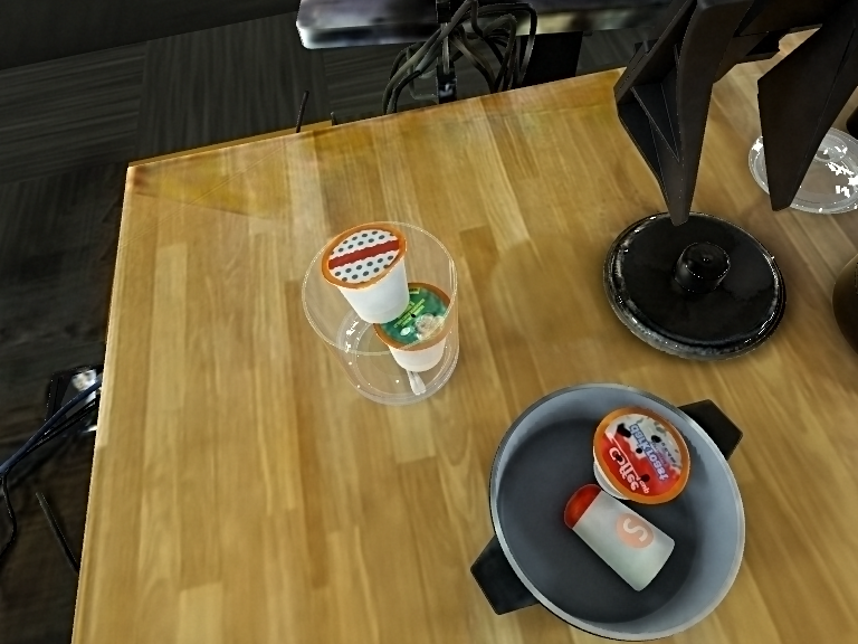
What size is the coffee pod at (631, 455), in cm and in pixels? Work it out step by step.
Real span ≈ 5.1 cm
Endpoints: (594, 455), (689, 455)
Apparent span = 689 - 594 = 95 px
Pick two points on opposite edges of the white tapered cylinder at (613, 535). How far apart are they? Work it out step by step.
Real span ≈ 3.1 cm
Endpoints: (599, 555), (632, 511)
Apparent span = √((632 - 599)² + (555 - 511)²) = 55 px
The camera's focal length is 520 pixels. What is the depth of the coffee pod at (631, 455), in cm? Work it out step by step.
Depth = focal length · real span / apparent span = 520 · 5.1 / 95 = 27.9 cm
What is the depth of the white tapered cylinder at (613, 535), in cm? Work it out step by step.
Depth = focal length · real span / apparent span = 520 · 3.1 / 55 = 29.3 cm
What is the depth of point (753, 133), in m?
0.449
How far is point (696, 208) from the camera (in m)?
0.418
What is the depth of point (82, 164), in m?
1.579
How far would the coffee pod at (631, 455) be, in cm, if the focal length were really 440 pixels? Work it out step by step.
Depth = focal length · real span / apparent span = 440 · 5.1 / 95 = 23.6 cm
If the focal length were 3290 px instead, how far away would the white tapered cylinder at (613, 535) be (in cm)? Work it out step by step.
Depth = focal length · real span / apparent span = 3290 · 3.1 / 55 = 185.4 cm
